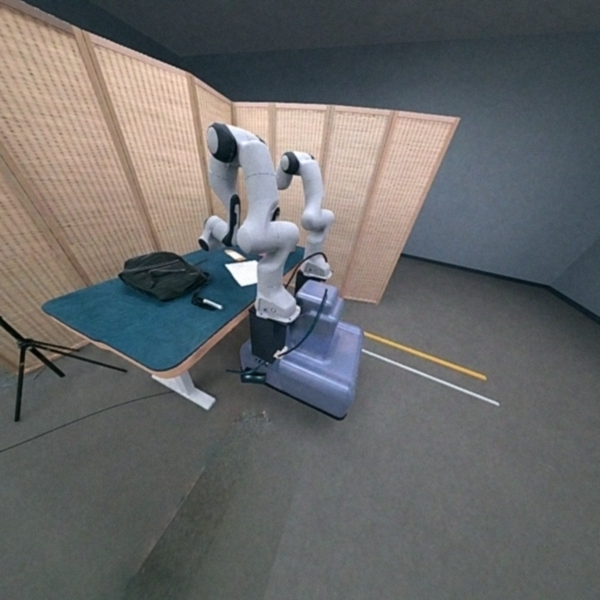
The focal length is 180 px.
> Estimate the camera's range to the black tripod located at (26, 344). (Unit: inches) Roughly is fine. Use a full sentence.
The black tripod located at (26, 344) has a depth from the camera of 39 in.
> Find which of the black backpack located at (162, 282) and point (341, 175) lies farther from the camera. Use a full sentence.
Of the black backpack located at (162, 282) and point (341, 175), the more remote from the camera is point (341, 175).
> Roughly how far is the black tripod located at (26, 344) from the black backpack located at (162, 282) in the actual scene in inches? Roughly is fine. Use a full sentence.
The real-world distance between the black tripod located at (26, 344) and the black backpack located at (162, 282) is approximately 36 in.
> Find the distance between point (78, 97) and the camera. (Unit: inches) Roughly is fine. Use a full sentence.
Point (78, 97) is at a depth of 38 in.
